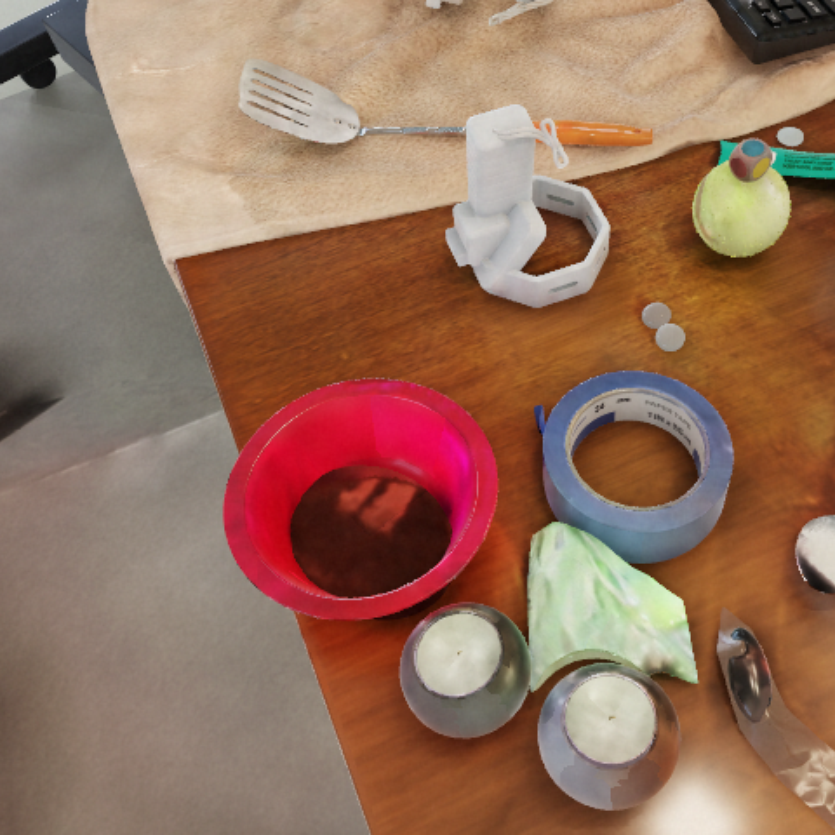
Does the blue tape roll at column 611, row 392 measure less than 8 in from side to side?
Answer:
yes
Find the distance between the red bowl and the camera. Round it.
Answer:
about 22 in
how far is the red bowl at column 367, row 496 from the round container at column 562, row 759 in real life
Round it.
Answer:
about 8 in
